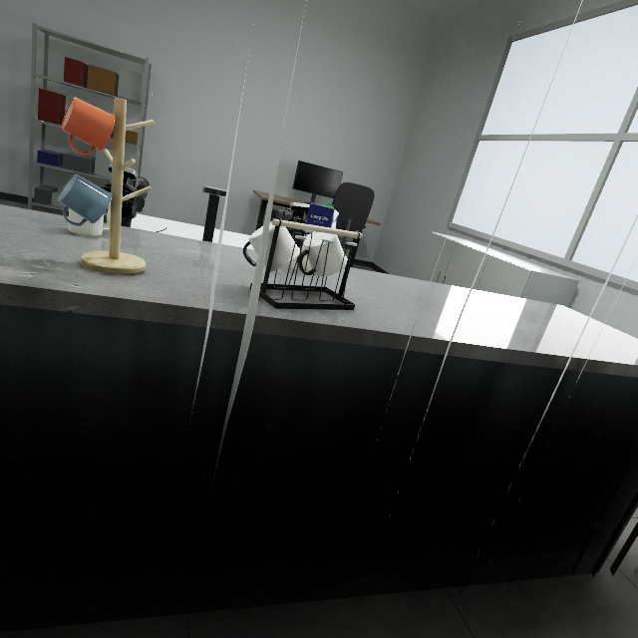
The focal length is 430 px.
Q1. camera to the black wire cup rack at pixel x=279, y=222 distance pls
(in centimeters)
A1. 91.2 cm.

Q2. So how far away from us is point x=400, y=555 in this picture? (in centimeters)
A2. 126.8 cm.

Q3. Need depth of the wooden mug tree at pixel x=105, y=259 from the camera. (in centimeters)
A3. 91.0 cm.

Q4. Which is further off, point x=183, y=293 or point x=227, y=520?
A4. Point x=227, y=520.

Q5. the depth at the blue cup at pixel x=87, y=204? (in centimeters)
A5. 83.2 cm.

